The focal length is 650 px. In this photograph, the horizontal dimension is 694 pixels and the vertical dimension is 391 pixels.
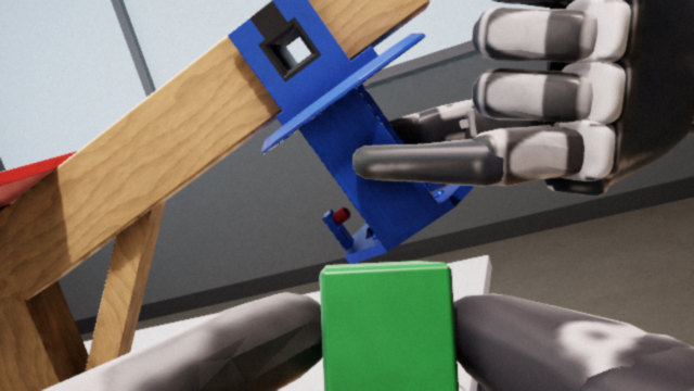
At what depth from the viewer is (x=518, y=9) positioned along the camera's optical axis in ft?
0.704

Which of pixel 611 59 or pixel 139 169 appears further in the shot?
pixel 139 169

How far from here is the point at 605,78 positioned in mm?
198

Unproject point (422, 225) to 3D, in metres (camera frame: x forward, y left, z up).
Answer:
(0.222, -0.026, -0.010)

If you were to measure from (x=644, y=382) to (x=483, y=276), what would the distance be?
758 millimetres

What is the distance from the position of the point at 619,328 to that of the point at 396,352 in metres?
0.028

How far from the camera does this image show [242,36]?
0.741 ft

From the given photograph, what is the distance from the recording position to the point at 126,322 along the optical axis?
0.261 m

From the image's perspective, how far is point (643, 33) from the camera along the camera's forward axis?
20.7 centimetres

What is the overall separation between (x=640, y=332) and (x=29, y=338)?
0.808ft

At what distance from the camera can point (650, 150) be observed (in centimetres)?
22.9

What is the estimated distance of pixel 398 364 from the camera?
0.085m

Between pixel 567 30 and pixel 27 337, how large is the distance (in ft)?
0.760

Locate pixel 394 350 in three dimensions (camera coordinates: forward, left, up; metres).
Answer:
(0.086, -0.006, -0.020)

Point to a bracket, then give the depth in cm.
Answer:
(343,102), 21.6 cm

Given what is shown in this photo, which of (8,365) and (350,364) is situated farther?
(8,365)

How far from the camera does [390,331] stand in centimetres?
8.6

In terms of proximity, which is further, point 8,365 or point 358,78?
point 8,365
